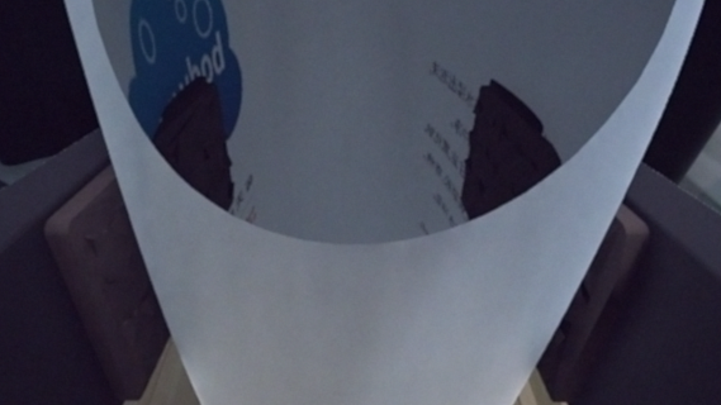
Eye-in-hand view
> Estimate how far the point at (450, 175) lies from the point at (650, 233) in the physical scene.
6.4cm
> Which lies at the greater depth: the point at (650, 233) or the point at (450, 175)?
The point at (450, 175)
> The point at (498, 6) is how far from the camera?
6.9cm
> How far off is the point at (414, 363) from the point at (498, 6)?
6.3cm
